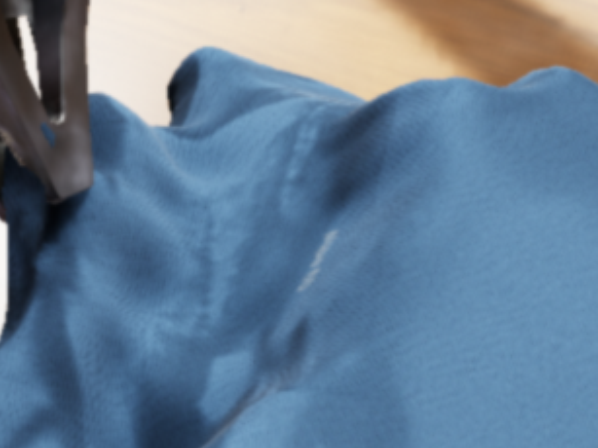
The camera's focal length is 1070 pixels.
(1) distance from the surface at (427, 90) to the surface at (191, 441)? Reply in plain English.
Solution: roughly 10 centimeters
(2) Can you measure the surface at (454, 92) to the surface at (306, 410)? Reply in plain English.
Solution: Straight line: 9 centimeters.
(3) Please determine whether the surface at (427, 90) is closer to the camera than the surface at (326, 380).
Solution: no
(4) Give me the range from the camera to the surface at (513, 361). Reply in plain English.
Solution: 20 centimeters, roughly.
